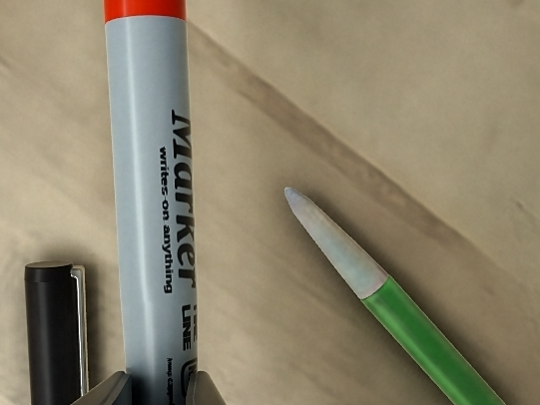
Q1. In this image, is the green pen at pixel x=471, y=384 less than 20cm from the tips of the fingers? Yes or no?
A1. yes

